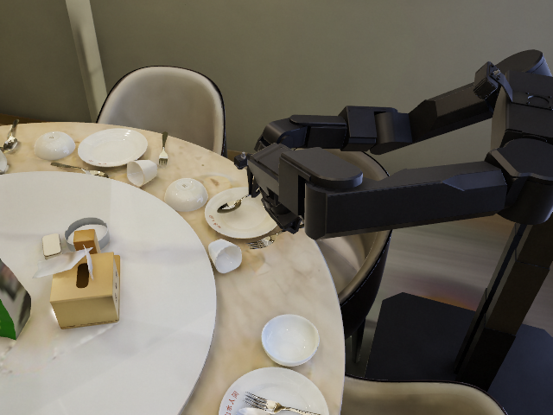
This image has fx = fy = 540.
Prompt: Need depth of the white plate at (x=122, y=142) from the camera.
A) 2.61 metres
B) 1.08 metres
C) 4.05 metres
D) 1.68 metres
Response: D

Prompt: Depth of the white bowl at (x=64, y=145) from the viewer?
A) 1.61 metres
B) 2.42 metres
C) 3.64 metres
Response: A

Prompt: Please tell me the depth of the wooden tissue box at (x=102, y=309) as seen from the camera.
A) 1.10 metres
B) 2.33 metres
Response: A

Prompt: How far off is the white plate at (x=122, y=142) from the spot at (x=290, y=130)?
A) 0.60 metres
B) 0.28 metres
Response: A

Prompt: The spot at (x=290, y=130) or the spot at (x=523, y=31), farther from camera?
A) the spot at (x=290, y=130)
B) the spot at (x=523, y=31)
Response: B

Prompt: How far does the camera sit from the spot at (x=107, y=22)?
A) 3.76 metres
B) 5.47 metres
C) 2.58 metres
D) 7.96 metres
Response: C

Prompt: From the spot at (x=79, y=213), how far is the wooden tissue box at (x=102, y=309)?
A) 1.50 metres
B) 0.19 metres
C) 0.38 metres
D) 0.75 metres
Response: C

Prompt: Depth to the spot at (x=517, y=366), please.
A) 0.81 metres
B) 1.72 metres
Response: B

